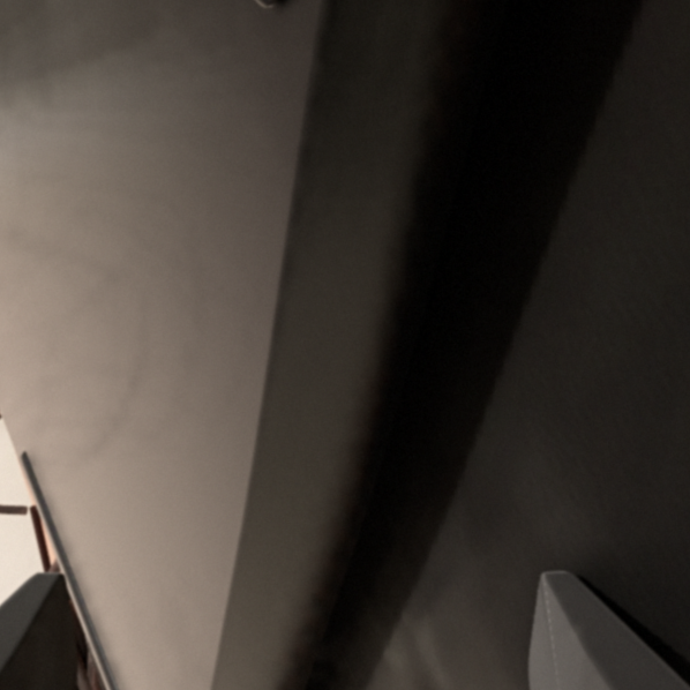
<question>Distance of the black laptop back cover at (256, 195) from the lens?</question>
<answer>96 millimeters</answer>
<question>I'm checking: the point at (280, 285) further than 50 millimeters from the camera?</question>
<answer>yes</answer>
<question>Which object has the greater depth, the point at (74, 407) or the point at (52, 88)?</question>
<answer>the point at (74, 407)</answer>
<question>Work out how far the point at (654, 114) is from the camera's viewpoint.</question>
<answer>82 millimeters</answer>
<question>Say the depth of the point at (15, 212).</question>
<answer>200 millimeters</answer>
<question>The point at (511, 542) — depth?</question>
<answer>117 millimeters</answer>
